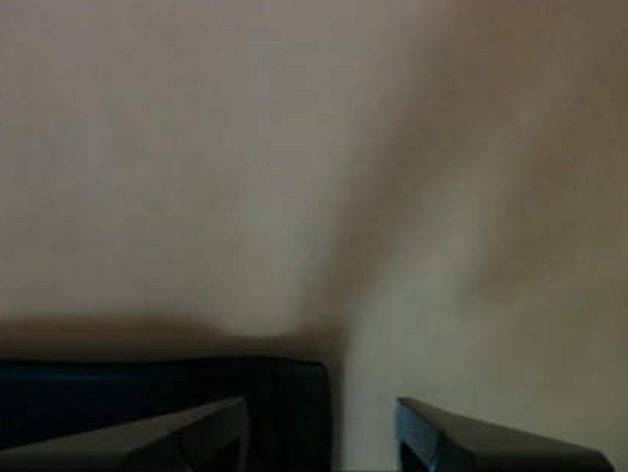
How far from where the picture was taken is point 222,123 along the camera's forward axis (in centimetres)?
16.0

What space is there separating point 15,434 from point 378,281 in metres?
0.135

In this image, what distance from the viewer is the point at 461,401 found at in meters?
0.166

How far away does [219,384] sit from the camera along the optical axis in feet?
0.535

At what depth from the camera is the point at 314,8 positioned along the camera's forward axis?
0.156 metres

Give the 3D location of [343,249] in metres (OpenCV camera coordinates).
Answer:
(0.010, 0.005, 0.162)

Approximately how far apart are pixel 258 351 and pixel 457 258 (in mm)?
75

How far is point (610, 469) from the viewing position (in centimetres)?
6.5

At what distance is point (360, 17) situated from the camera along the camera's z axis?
15.6 cm

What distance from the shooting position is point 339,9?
15.6 centimetres

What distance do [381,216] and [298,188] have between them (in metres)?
0.029

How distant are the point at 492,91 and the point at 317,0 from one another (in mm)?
61

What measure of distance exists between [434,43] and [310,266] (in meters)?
0.080

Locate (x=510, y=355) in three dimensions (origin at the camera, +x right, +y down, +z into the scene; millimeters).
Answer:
(69, 42, 164)

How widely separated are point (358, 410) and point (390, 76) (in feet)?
0.369

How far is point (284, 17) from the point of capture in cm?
15.6

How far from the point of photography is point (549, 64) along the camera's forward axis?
15.5 centimetres

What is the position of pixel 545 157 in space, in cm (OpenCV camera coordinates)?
(7.6, -2.5, 15.8)
